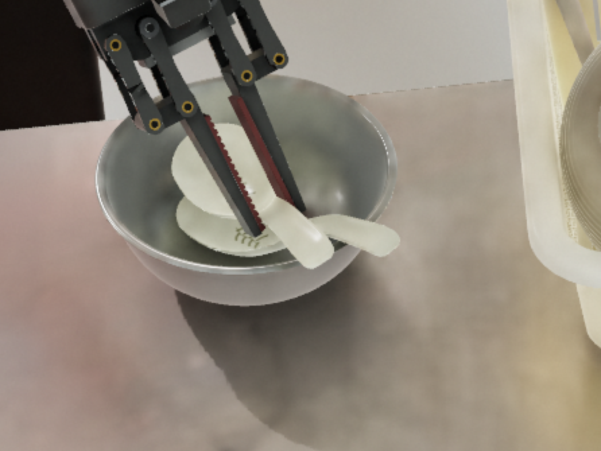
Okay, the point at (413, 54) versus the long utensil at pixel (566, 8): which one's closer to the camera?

The long utensil at pixel (566, 8)

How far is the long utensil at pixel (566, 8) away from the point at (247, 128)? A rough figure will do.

22cm

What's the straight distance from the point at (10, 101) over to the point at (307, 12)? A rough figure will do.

106cm

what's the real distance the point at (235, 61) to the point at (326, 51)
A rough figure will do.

149cm

